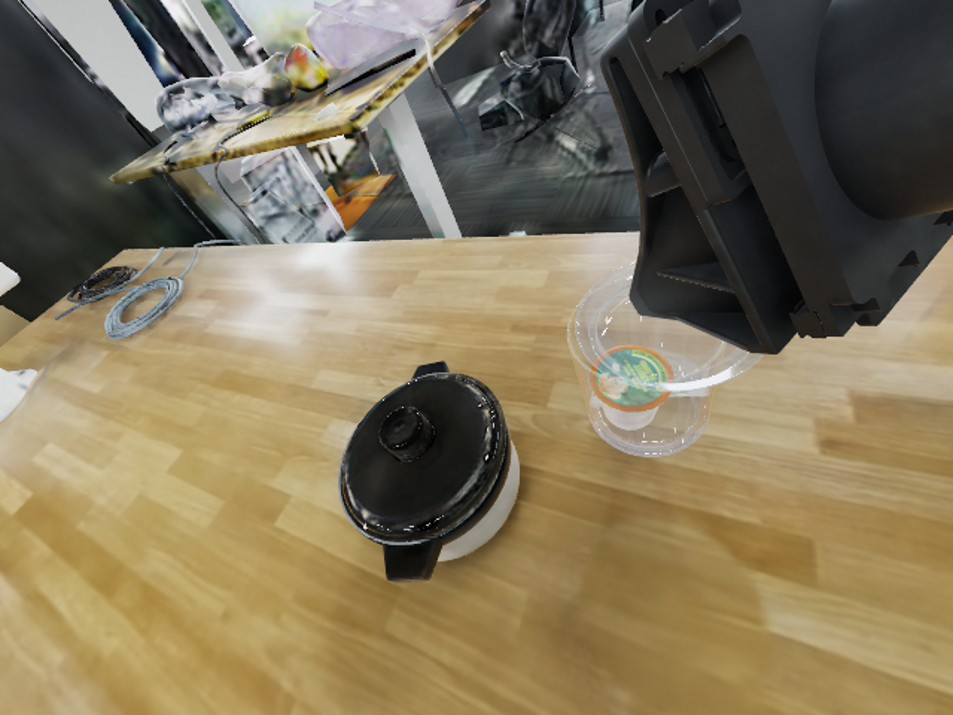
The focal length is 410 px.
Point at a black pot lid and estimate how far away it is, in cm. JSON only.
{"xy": [420, 466], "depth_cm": 25.6}
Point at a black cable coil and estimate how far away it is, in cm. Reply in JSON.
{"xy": [88, 285], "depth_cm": 90.8}
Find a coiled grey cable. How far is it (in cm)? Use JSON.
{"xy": [116, 329], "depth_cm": 70.8}
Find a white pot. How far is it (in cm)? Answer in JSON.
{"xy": [410, 562], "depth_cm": 23.8}
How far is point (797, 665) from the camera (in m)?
0.201
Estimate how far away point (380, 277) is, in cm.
55.4
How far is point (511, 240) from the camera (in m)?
0.509
